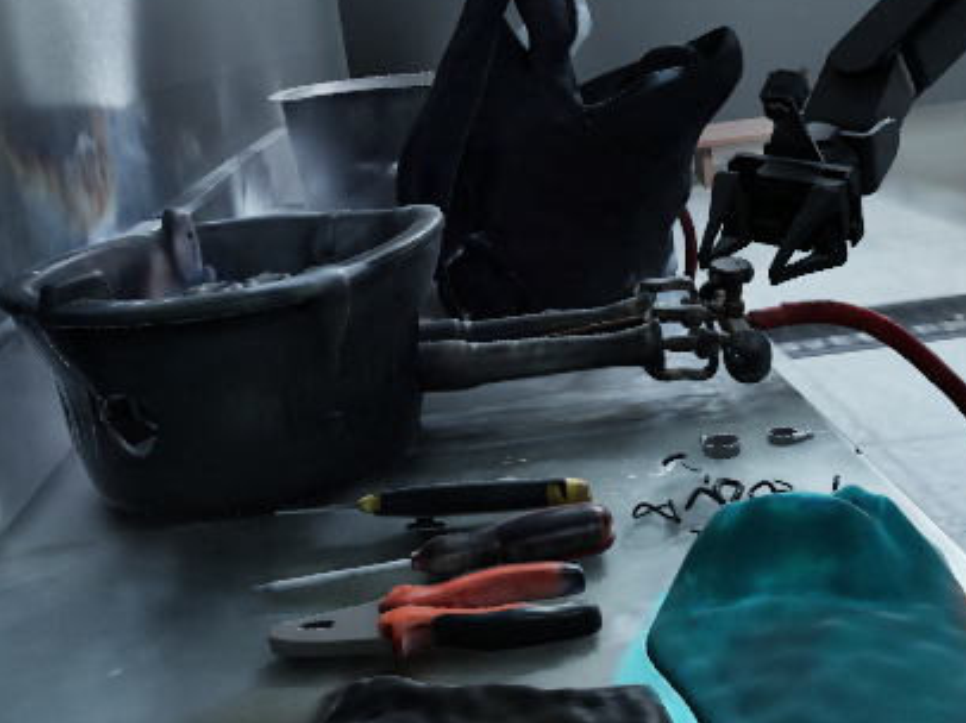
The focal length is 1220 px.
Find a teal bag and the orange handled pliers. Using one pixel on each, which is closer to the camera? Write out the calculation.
Teal bag: at (845, 698), depth ≈ 49.8 cm
Orange handled pliers: at (486, 617), depth ≈ 59.6 cm
Compare the depths: 49.8 < 59.6
Closer: teal bag
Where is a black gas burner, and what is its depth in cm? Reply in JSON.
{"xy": [239, 312], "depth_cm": 75.0}
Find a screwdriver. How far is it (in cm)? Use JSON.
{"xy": [538, 543], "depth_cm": 67.1}
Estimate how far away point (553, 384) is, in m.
1.016
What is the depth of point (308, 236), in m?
1.050
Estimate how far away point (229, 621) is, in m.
0.676
